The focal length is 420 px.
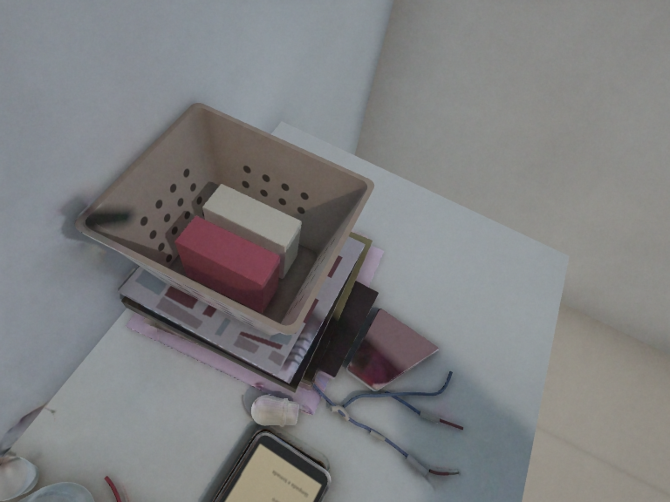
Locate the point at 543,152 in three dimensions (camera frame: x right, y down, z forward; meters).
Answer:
(0.524, -0.247, 1.057)

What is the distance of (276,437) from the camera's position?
0.401 metres

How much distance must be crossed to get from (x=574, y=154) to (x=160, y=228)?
99.5 centimetres

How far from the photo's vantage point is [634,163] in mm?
975

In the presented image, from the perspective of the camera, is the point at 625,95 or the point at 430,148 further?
the point at 430,148

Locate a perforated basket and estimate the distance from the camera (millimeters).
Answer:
(326,210), 427 millimeters

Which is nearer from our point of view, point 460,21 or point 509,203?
point 460,21

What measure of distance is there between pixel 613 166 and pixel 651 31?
0.318m

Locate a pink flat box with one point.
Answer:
[382,343]

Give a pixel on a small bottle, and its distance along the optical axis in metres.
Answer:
[278, 413], 0.406 metres

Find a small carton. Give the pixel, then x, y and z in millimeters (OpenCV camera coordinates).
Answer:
(233, 272), at (-91, 19, 374)

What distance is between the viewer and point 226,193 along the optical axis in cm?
41.1

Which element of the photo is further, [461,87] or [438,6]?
[461,87]

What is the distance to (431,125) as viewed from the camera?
114.0cm

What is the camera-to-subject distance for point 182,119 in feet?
1.279

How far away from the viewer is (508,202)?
4.034 ft

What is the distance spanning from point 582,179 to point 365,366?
2.969 feet

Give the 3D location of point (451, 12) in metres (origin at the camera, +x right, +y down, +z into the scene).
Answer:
(0.249, -0.510, 0.898)

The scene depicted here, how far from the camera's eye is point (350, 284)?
49.0 cm

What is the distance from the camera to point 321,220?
0.438m

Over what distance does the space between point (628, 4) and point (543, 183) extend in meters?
0.453
